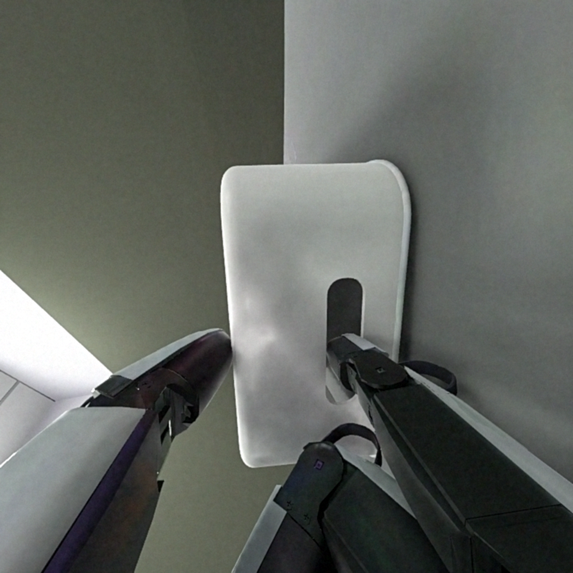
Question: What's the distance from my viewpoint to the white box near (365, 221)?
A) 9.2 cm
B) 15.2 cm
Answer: A

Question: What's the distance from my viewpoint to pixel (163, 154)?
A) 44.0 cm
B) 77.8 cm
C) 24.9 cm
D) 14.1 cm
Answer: B

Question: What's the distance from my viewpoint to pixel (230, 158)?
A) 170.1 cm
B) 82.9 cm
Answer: B

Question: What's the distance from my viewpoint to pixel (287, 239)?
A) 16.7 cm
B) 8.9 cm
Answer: B

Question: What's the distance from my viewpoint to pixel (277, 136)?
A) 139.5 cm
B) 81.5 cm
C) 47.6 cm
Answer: B

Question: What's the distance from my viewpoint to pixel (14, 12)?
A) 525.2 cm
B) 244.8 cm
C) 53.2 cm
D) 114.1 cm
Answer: C

